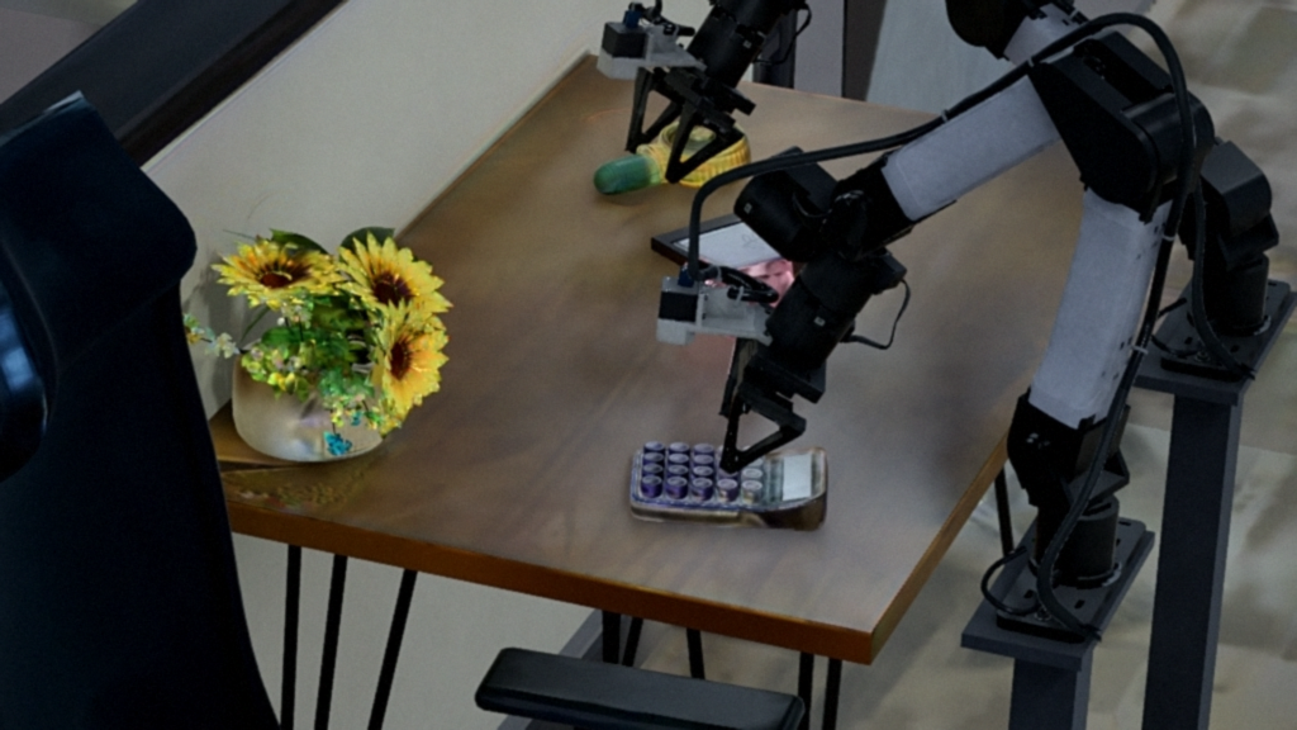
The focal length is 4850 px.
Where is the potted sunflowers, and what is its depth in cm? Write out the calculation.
Pixel: (312, 413)
Endpoints: (207, 345), (445, 342)
Size in the image = sqrt((445 - 207)^2 + (345 - 342)^2) = 238 px
Real size: about 19.4 cm
Depth = focal length * real size / size in the image = 4850 * 19.4 / 238 = 395.3 cm
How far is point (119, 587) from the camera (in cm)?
359.4
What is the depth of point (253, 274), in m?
3.881
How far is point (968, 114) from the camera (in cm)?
364.8
